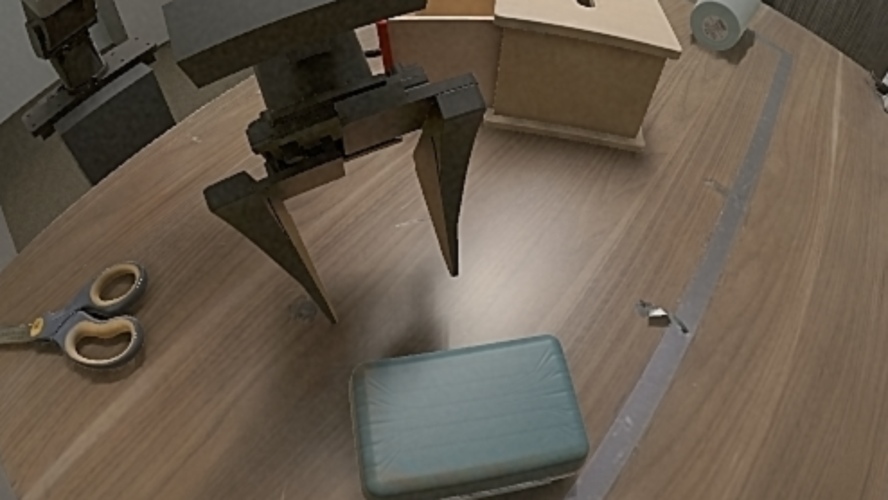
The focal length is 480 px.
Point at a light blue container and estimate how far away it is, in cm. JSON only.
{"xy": [407, 446], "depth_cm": 22.4}
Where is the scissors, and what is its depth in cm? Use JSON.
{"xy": [49, 328], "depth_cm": 29.2}
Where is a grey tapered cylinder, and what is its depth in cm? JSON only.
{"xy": [728, 11], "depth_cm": 45.9}
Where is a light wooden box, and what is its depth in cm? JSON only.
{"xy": [558, 58], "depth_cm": 34.4}
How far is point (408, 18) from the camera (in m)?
0.346
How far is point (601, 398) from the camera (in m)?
0.284
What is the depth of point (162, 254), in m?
0.343
